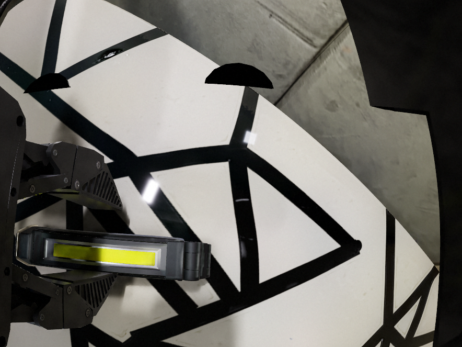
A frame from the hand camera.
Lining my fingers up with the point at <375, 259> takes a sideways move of 10.6 inches to the right.
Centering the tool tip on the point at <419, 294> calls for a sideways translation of 14.2 inches to the right.
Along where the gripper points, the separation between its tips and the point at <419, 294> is 4.2 inches.
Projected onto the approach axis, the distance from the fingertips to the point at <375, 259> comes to 3.4 inches.
